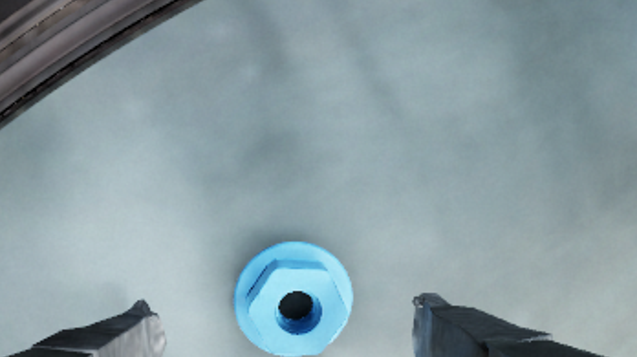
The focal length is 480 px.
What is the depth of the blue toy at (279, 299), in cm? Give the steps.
Actual size ≈ 3.4 cm
Endpoints: (234, 299), (352, 299)
Size in pixels = 352 − 234 = 118 px
Distance from the camera = focal length × actual size / size in pixels = 480 × 3.4 / 118 = 13.8 cm
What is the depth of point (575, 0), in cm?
13.1
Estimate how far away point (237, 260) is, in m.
0.139
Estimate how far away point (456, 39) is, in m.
0.131
